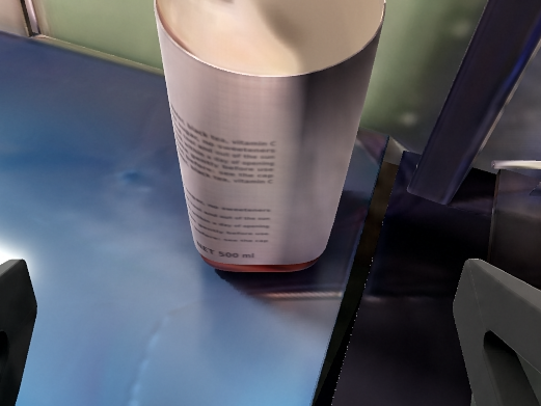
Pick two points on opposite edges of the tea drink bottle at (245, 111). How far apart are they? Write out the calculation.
Real size ≈ 5.8 cm
Edge pixels: (170, 111), (362, 111)
Size in the image = 362 - 170 = 192 px
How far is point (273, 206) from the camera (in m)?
0.195
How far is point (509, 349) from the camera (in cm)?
10.5
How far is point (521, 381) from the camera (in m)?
0.101
